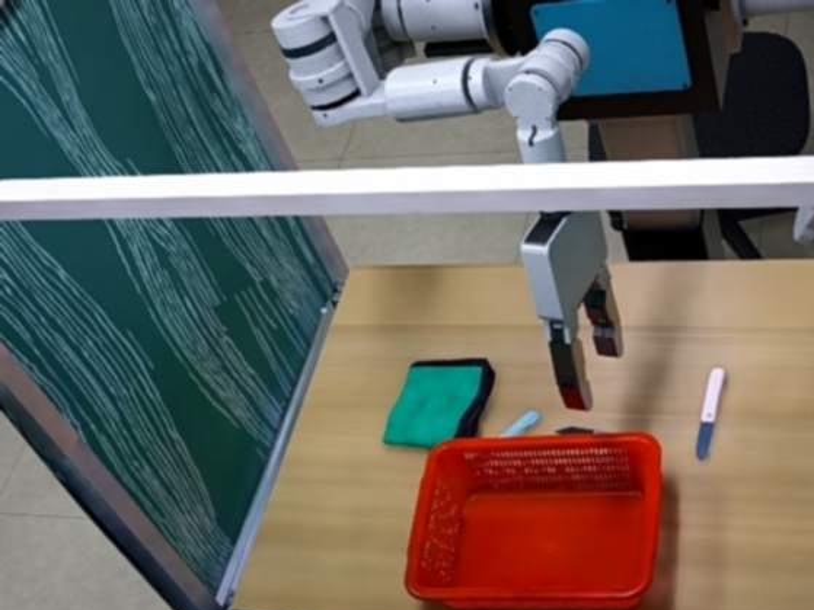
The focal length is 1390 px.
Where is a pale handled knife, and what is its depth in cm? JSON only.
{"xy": [709, 399], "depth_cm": 211.9}
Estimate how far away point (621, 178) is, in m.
1.162
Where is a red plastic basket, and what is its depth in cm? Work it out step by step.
Pixel: (581, 559)
Endpoints: (413, 520), (659, 520)
Apparent size = 659 - 413 = 246 px
Actual size: about 35.8 cm
Depth = focal length * actual size / apparent size = 1390 * 35.8 / 246 = 202.3 cm
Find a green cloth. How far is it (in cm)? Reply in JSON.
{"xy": [456, 401], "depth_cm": 222.0}
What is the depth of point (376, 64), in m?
2.156
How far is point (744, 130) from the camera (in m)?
2.845
